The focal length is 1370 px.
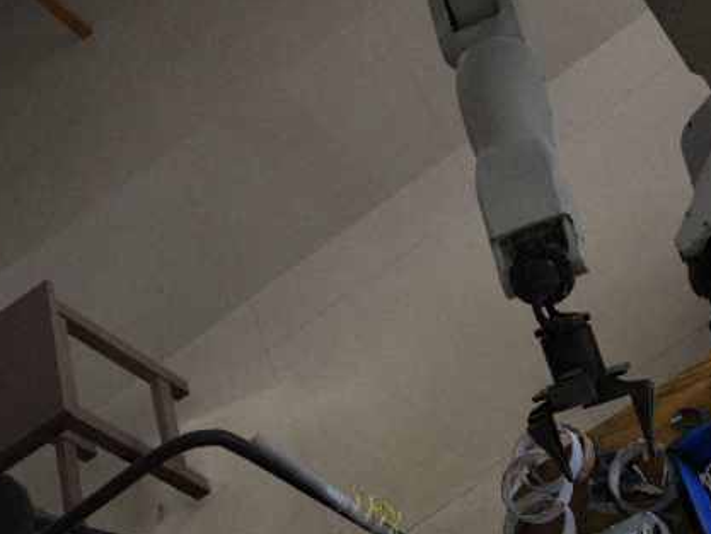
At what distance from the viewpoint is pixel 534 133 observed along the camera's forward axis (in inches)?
59.38

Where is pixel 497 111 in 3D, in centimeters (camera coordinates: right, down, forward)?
(15.9, -17.5, 153.5)

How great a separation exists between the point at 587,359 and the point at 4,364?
179.9 centimetres

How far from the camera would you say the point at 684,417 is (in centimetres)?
162.1

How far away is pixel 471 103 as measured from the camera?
5.143 ft

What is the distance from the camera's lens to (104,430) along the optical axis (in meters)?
2.863

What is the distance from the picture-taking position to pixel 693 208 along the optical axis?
4.266ft

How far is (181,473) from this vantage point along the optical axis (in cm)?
303.6

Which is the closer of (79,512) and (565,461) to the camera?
(565,461)

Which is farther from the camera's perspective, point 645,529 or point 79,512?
point 79,512

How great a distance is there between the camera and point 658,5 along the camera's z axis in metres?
1.642

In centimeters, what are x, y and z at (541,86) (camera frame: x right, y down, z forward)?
(21.4, -20.9, 157.1)

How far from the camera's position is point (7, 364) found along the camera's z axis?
292.1 cm

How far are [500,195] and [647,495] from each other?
1.356 feet

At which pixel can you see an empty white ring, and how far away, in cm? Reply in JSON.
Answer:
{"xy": [618, 459], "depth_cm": 161.3}

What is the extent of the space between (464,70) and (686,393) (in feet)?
1.542

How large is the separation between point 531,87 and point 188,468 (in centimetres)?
175.1
